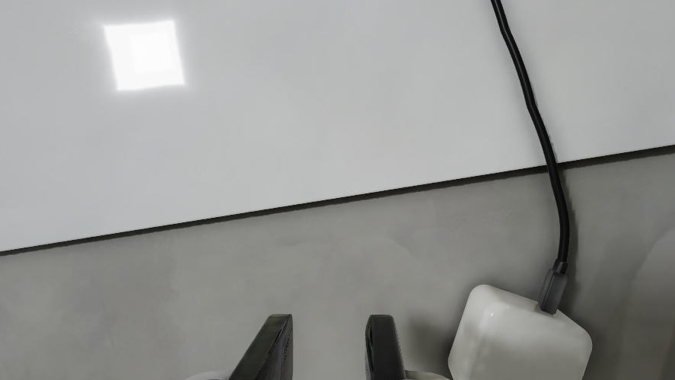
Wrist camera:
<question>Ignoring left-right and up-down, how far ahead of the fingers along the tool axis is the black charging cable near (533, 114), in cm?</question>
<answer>I'd say 4.6 cm.</answer>
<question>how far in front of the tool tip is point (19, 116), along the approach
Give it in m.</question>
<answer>0.059 m ahead.</answer>
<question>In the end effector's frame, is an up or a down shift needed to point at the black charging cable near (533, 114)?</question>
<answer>Move the gripper up.</answer>
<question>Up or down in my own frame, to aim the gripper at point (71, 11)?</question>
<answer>You'd move up.</answer>
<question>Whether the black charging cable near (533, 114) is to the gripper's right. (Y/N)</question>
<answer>Y</answer>
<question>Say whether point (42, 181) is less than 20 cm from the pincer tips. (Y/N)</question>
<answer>Y</answer>
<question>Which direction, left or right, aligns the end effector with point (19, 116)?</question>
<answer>Left!</answer>
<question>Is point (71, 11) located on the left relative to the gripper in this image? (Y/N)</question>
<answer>Y</answer>
